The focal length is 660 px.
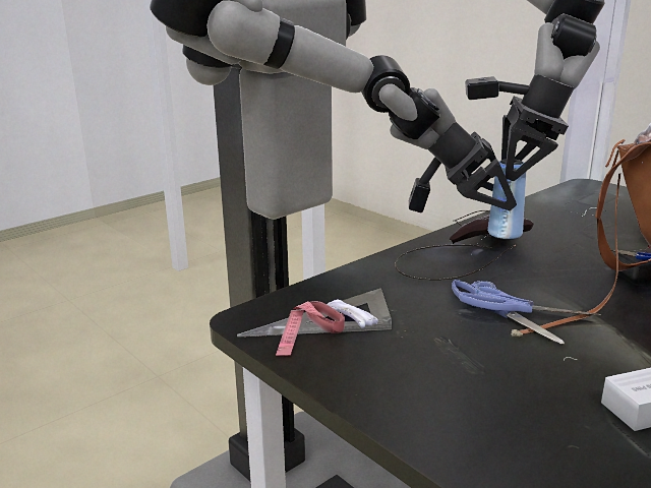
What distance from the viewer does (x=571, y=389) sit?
771 millimetres

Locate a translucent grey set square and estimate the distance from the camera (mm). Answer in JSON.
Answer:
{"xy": [376, 305], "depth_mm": 961}

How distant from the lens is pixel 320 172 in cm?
131.6

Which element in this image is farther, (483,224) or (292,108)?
(292,108)

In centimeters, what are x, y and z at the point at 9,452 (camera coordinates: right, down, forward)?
(-99.1, 65.6, 205.4)

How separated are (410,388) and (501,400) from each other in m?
0.102

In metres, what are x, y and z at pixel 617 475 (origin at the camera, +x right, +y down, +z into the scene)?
(0.278, 0.220, 0.642)

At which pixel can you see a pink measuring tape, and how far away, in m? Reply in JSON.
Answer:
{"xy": [338, 323], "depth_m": 0.882}

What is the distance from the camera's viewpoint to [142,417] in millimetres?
2217

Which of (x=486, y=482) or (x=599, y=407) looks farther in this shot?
(x=599, y=407)

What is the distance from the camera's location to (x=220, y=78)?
114.8 centimetres

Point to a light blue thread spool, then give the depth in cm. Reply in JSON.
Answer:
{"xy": [501, 226], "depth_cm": 98.9}

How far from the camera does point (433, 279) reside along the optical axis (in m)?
1.042

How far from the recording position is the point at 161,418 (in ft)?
7.255

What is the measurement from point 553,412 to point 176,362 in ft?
6.537

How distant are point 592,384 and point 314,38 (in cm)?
54.5

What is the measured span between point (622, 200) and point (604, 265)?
1.167 feet

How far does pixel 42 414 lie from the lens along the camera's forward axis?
2.235 meters

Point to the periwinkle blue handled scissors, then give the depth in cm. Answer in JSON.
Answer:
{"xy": [506, 303], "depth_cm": 91.7}

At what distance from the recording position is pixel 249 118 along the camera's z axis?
1229 mm
